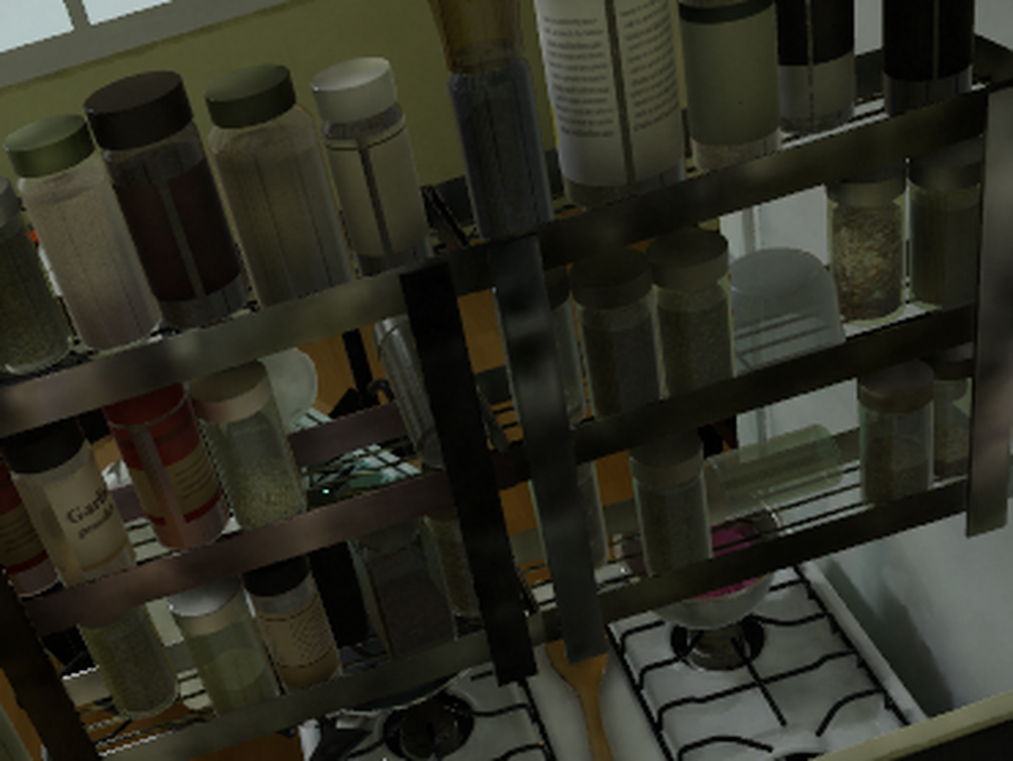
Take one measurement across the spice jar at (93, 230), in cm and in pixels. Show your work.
Real size ≈ 4.3 cm
Opposite edges: (42, 249), (123, 219)
Size in pixels = √((123 - 42)² + (249 - 219)²) = 86 px
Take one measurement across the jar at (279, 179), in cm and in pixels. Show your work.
Real size ≈ 5.1 cm
Opposite edges: (224, 196), (325, 166)
Size in pixels = √((325 - 224)² + (196 - 166)²) = 105 px
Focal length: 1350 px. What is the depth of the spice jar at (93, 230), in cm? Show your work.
Distance = focal length · real size / size in pixels = 1350 · 4.3 / 86 = 67.5 cm
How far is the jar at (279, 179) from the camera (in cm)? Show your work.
Distance = focal length · real size / size in pixels = 1350 · 5.1 / 105 = 65.6 cm
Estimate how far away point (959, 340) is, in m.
0.766
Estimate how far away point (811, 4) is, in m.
0.676
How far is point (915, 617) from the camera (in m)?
1.405
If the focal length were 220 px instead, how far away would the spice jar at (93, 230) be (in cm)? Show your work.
Distance = focal length · real size / size in pixels = 220 · 4.3 / 86 = 11.0 cm
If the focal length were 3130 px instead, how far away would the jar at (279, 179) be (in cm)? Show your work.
Distance = focal length · real size / size in pixels = 3130 · 5.1 / 105 = 152.0 cm
